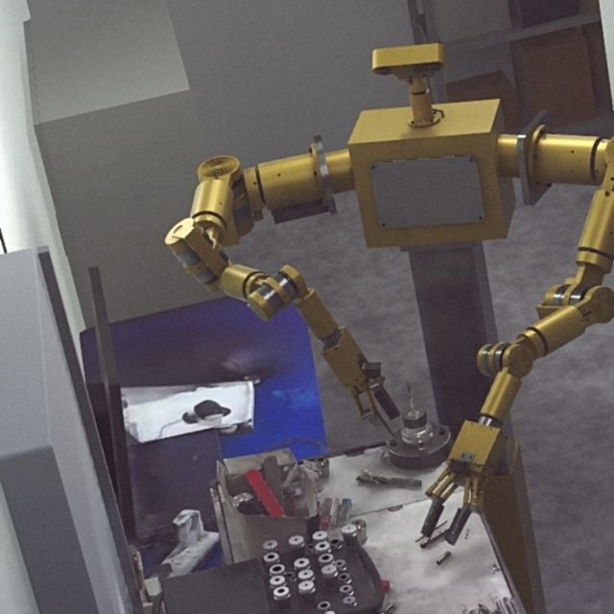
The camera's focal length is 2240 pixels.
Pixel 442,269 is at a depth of 4.85 m.
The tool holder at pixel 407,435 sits 4.54 m from the camera.
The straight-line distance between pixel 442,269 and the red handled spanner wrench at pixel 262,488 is 0.70 m.
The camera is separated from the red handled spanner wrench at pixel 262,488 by 4.46 m.
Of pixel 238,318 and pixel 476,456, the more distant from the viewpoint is pixel 238,318.
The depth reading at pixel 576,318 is 4.40 m.
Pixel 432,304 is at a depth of 4.90 m.
